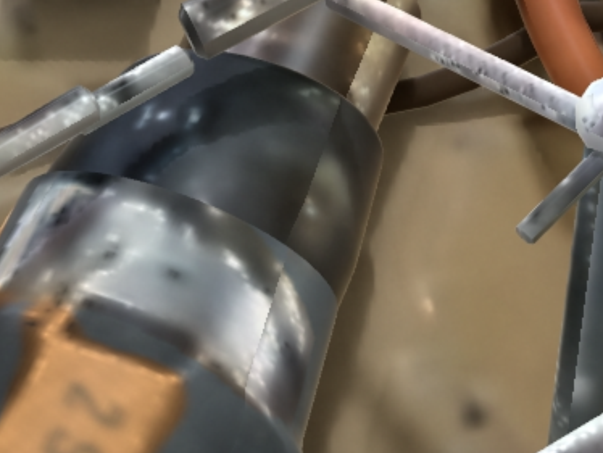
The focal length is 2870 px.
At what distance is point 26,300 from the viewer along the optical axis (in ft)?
1.29

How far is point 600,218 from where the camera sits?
36.0 cm

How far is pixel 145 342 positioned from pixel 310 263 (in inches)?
1.21

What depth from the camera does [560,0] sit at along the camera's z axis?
0.44 metres

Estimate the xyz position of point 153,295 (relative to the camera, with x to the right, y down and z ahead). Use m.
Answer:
(-0.020, 0.009, 0.390)

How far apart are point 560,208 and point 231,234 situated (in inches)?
2.34

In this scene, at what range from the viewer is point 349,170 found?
413 mm

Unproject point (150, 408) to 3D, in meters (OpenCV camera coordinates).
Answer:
(-0.020, 0.024, 0.382)

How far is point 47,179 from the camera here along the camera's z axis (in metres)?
0.41

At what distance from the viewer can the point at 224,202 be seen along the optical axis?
0.40 meters

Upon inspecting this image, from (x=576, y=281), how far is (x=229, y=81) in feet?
0.23

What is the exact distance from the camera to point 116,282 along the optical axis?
391 millimetres

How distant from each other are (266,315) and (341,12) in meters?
0.04

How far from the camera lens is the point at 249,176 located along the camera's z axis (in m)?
0.40

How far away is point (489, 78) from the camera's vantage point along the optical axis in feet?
1.22

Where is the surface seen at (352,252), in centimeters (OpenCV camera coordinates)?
(0.7, 0.4, 41.6)
